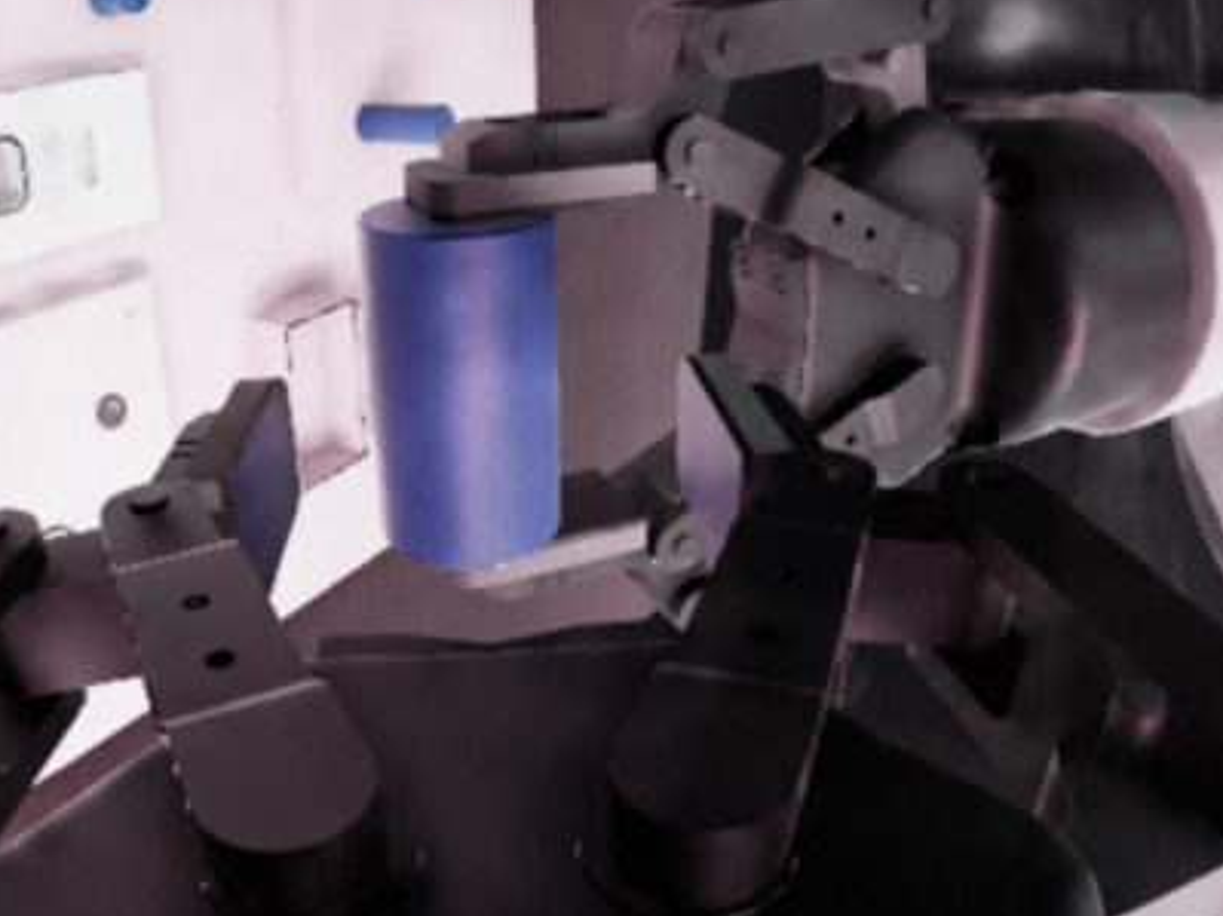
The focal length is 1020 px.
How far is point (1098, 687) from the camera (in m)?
0.08
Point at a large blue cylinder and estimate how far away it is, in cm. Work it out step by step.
Position in the image: (488, 310)
Edge pixels: (367, 383), (557, 381)
Size in pixels = √((557 − 367)² + (383 − 381)²) = 190 px
Physical size ≈ 3.1 cm
Depth = focal length × physical size / size in pixels = 1020 × 3.1 / 190 = 16.6 cm
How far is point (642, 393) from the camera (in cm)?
67.9
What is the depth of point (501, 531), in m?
0.17
